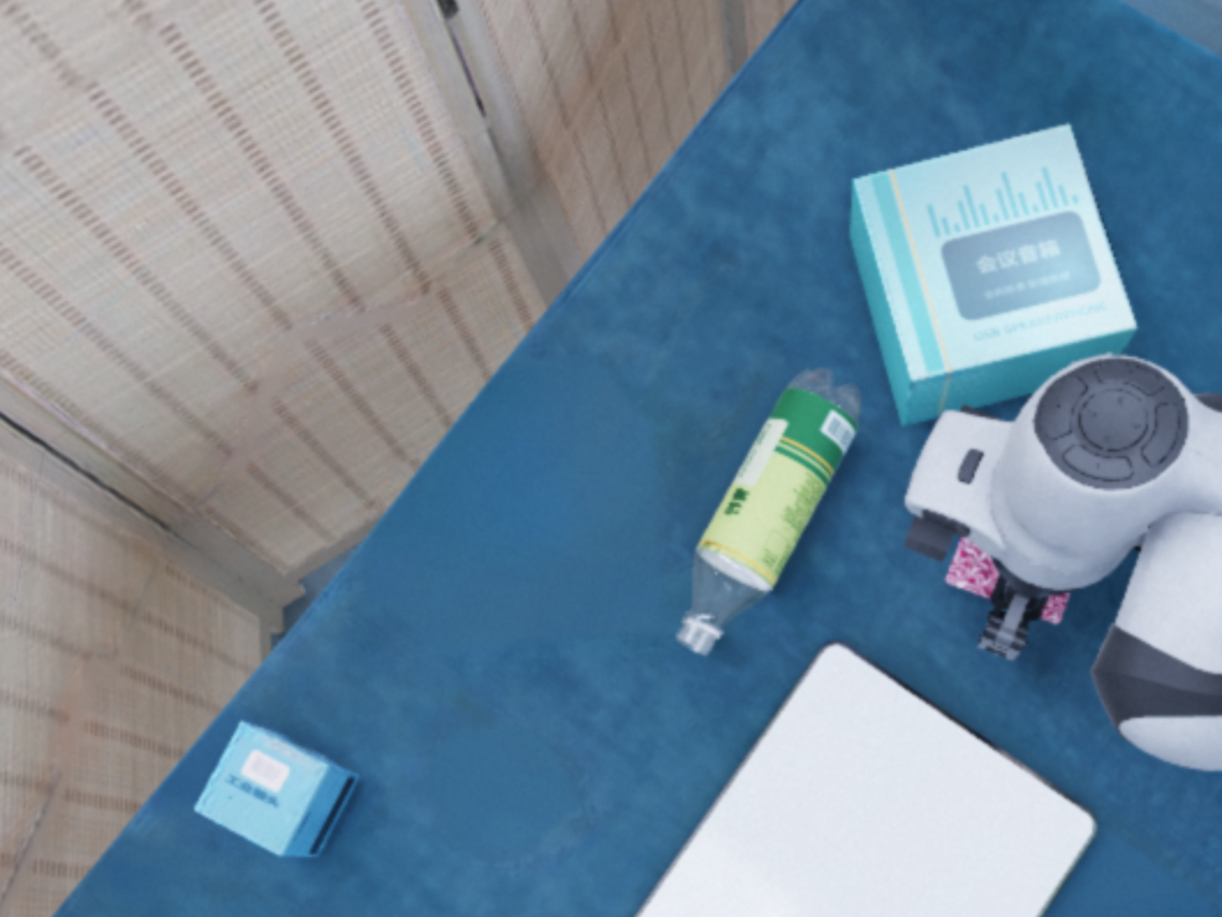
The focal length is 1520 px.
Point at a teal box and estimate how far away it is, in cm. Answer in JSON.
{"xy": [973, 318], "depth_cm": 104.3}
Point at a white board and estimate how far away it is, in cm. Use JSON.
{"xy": [894, 874], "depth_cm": 104.1}
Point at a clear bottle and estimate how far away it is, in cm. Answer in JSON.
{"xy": [748, 529], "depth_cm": 105.2}
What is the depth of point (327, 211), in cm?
128.1
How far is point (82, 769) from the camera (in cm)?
133.8
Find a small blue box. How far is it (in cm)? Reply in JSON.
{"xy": [274, 797], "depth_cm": 100.6}
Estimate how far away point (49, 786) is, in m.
1.28
